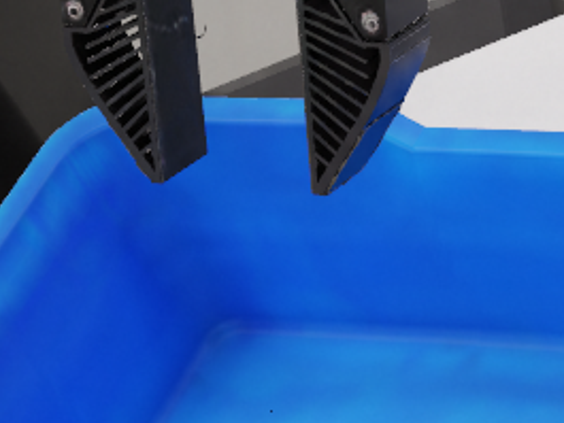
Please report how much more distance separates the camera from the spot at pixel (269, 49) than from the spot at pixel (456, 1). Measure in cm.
53.3 centimetres

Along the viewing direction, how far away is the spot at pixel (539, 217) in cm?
89.5 centimetres

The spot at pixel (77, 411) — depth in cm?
95.8 centimetres

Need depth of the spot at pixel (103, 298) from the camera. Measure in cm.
96.7 centimetres

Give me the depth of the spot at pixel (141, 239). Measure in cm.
97.8 centimetres

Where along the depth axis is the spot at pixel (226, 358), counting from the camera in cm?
98.7 centimetres

